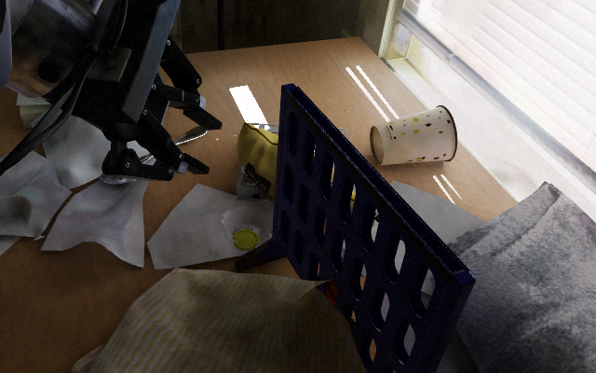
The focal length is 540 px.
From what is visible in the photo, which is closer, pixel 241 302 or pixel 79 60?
pixel 79 60

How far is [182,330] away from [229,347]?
50 millimetres

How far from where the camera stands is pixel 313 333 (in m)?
0.490

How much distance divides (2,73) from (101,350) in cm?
33.1

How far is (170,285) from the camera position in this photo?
585mm

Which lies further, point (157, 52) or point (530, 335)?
point (530, 335)

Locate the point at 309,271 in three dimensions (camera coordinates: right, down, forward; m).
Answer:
(0.012, 0.091, 0.577)

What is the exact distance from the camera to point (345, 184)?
1.510 ft

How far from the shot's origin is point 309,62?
1.029 meters

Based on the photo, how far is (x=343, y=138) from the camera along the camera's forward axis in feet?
1.475

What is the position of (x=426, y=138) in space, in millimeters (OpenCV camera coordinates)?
(186, -69, 775)

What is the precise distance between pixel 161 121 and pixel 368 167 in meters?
0.196

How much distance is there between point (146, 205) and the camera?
2.322 feet

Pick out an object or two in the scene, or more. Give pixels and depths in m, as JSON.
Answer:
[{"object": "white crumpled paper", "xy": [94, 218], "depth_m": 0.658}, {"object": "silver spoon", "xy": [186, 137], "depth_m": 0.812}, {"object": "patterned paper cup", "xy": [390, 141], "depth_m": 0.772}, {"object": "white napkin", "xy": [192, 235], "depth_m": 0.655}, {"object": "yellow disc", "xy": [245, 241], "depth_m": 0.668}]

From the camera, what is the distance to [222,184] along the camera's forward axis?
2.466 ft

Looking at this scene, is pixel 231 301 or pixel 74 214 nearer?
pixel 231 301

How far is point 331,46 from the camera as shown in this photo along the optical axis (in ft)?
3.569

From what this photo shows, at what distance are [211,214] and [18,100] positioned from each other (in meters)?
0.364
